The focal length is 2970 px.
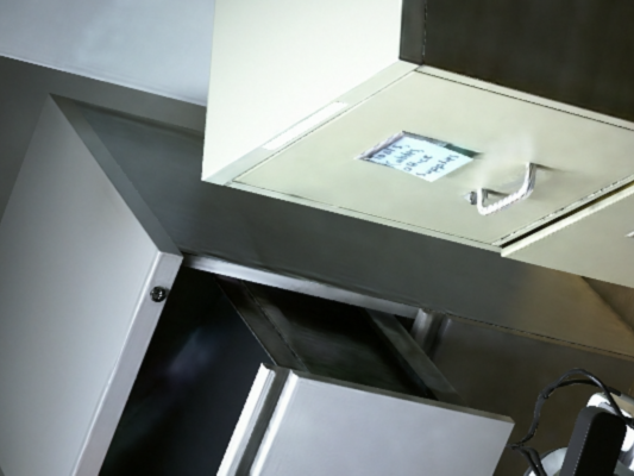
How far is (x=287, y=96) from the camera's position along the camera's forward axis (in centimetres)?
280.3

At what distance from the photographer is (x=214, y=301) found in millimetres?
3458

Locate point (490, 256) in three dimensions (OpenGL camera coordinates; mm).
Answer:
(215, -23, -3672)

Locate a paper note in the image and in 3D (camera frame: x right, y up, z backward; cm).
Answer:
[431,155], at (10.9, 7.9, -282.5)

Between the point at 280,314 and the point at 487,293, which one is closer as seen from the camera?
the point at 280,314

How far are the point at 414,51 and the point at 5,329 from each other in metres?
1.08

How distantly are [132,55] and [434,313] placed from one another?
0.51 meters

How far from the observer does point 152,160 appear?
3.52 metres

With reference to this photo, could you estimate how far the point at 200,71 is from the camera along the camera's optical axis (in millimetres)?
3626

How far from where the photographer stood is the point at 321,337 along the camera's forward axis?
10.647ft

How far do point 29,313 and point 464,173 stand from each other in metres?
0.81

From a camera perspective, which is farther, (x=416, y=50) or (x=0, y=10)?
(x=0, y=10)

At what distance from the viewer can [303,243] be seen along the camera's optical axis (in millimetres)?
3436

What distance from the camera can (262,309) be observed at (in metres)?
3.25

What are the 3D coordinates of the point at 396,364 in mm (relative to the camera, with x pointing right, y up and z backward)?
(87, -139, -3254)

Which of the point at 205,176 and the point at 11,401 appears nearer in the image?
the point at 205,176

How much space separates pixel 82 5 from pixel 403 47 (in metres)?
0.97

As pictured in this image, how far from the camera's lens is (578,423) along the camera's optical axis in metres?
2.21
